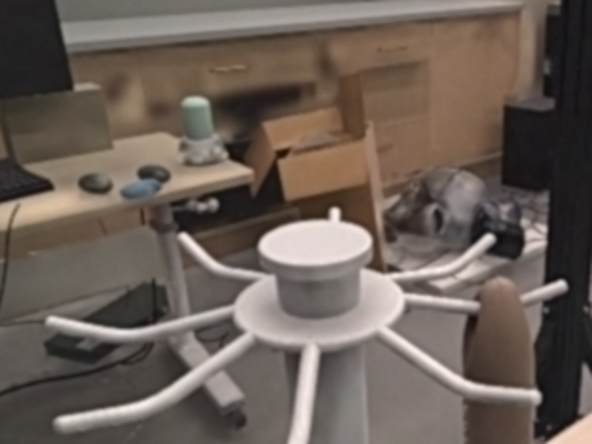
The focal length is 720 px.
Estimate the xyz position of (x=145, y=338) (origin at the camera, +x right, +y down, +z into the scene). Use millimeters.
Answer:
(-32, 27, 171)

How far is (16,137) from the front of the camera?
1.94 meters

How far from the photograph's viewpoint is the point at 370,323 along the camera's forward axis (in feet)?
0.52

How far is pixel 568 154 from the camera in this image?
4.623 ft

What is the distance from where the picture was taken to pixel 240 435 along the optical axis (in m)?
1.85

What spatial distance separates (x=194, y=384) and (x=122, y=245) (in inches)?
75.91

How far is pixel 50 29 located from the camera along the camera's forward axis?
6.099ft

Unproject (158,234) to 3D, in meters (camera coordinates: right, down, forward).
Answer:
(-0.342, 0.039, 2.033)

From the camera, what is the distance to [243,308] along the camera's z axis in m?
0.17

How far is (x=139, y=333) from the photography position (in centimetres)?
17.2

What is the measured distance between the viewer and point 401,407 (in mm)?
1872

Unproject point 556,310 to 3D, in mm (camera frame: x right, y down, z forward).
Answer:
(573, 195, 1506)

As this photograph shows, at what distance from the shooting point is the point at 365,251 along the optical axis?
15.7 cm
